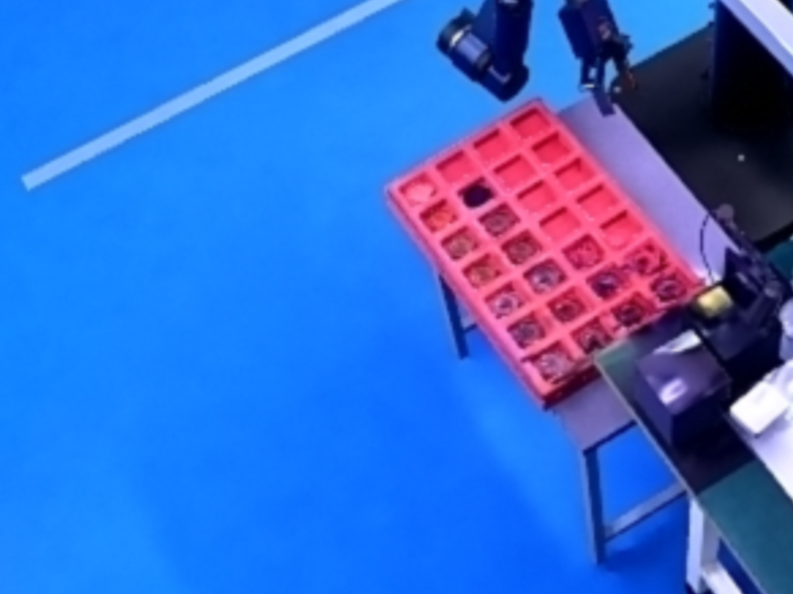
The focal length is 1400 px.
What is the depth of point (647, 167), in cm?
266.6
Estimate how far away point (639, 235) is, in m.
2.518
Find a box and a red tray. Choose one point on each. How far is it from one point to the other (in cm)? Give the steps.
Box: pixel (674, 374), depth ≈ 215.9 cm
Red tray: pixel (540, 164), depth ≈ 262.5 cm
Gap across the image ≈ 38.8 cm
Depth gap = 262.5 - 215.9 = 46.6 cm
Total distance = √(gap across the image² + depth gap²) = √(38.8² + 46.6²) = 60.6 cm
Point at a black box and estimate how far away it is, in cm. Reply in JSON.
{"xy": [737, 336], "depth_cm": 219.2}
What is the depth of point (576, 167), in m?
2.637
